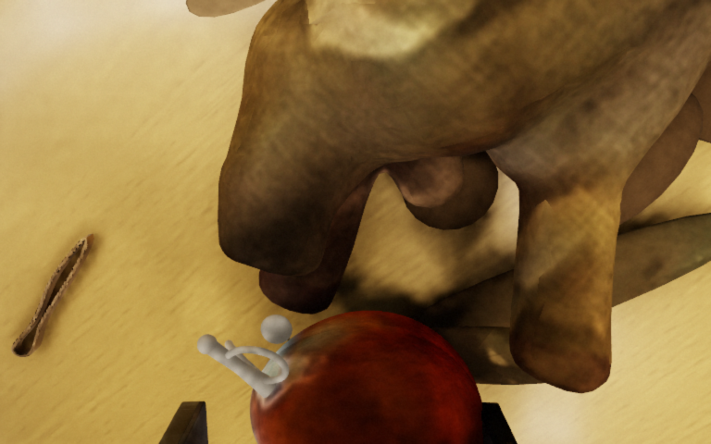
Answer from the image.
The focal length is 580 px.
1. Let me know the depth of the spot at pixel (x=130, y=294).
about 22 cm
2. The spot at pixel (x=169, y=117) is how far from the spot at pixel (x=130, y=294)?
about 7 cm
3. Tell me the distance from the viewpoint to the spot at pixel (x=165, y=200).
about 21 cm
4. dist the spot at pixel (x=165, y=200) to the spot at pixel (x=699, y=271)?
about 20 cm
